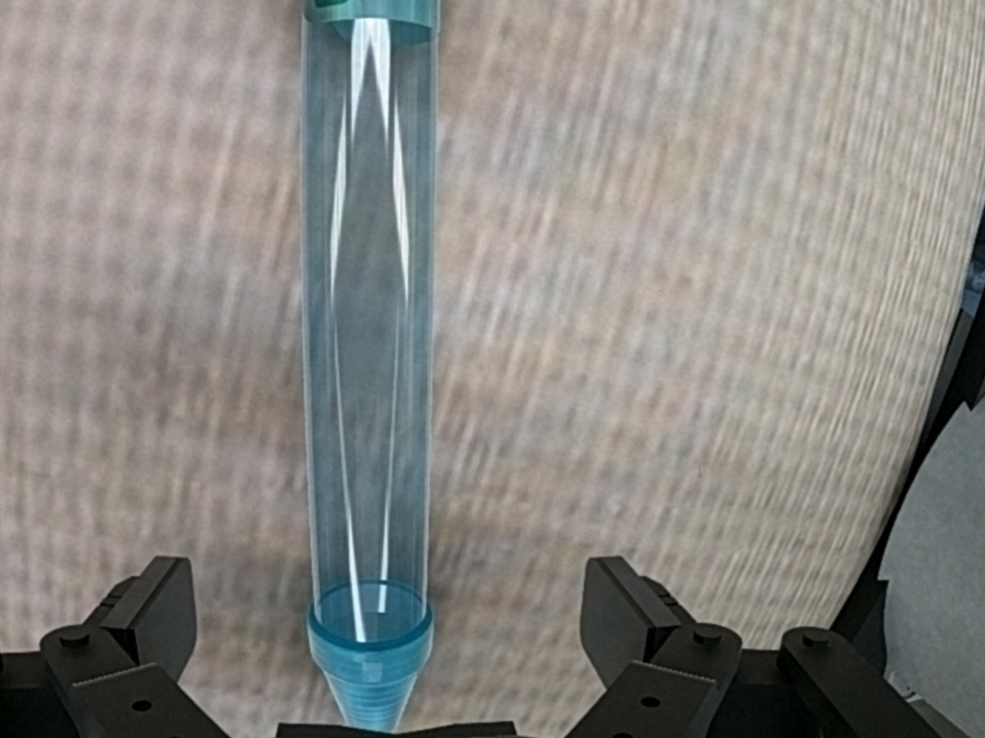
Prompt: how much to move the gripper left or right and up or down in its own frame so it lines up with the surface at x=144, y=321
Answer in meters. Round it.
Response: left 0.06 and up 0.06

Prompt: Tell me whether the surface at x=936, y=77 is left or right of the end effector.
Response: right

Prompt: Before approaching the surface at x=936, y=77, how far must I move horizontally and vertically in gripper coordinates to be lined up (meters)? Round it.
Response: right 0.19 and up 0.15

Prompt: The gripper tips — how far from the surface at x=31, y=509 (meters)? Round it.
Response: 0.10

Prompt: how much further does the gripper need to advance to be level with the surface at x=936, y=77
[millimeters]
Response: 35

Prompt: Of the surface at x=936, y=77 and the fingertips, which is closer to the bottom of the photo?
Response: The fingertips

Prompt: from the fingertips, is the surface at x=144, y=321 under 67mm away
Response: No

